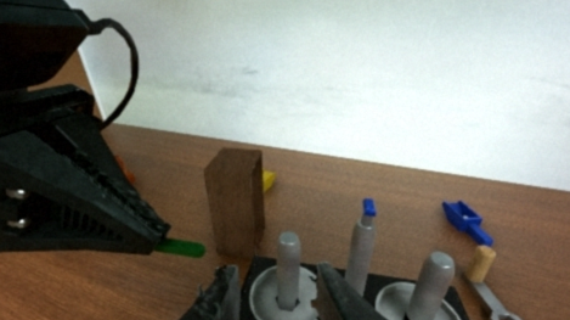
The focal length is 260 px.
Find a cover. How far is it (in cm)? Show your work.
Position in the image: (235, 231)
Edge pixels: (232, 148), (236, 256)
Span in pixels = sqrt((236 - 232)^2 + (256 - 148)^2) = 108 px
Physical span ≈ 13.5 cm
Depth = focal length * physical span / span in pixels = 260 * 13.5 / 108 = 32.5 cm
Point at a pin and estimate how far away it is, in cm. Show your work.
Position in the image: (181, 247)
Edge pixels: (156, 243), (205, 251)
Span in pixels = sqrt((205 - 156)^2 + (251 - 243)^2) = 50 px
Physical span ≈ 2.8 cm
Depth = focal length * physical span / span in pixels = 260 * 2.8 / 50 = 14.6 cm
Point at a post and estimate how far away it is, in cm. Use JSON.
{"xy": [359, 278], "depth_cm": 12.0}
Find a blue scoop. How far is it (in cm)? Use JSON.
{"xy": [450, 211], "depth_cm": 38.2}
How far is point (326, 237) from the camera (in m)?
0.36
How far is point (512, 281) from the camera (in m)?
0.29
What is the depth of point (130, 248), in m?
0.14
